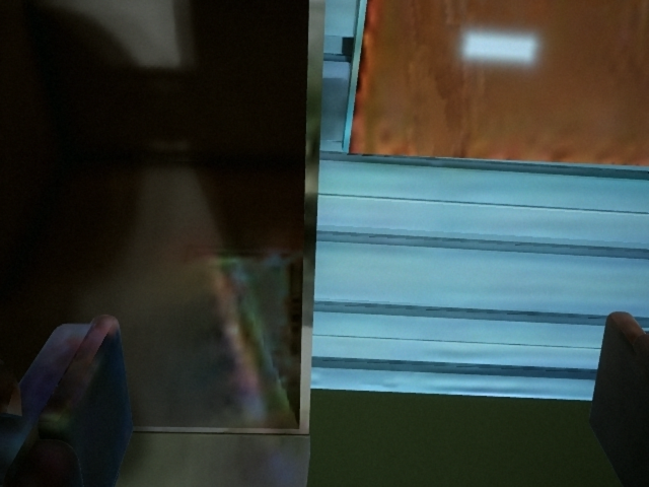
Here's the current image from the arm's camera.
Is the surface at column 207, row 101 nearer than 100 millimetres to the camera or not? No
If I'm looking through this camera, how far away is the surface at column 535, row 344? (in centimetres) That's 36.3 centimetres.
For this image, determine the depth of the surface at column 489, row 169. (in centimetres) About 29.0 centimetres from the camera.
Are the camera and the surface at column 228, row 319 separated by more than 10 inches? No
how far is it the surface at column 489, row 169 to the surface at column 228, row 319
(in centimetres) The distance is about 13.2 centimetres.
